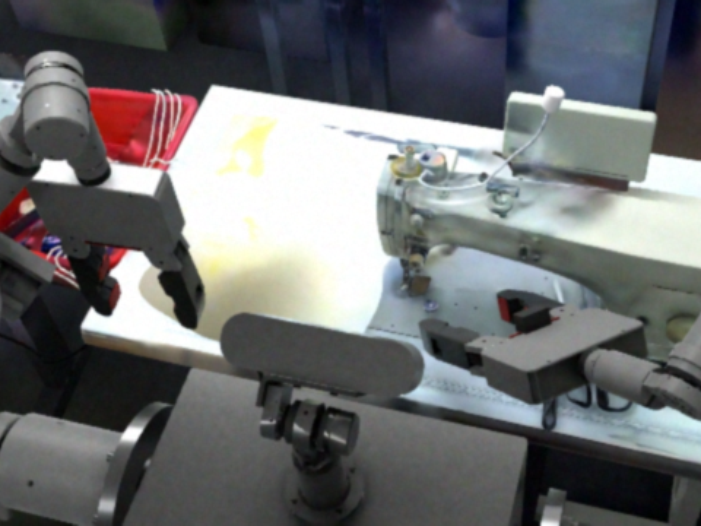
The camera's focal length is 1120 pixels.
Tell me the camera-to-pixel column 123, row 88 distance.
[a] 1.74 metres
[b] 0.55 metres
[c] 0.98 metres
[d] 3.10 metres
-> [d]
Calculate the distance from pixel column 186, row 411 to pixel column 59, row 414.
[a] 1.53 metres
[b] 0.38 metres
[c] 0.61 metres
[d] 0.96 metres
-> [a]
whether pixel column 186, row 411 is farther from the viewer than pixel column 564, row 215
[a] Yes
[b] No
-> [b]
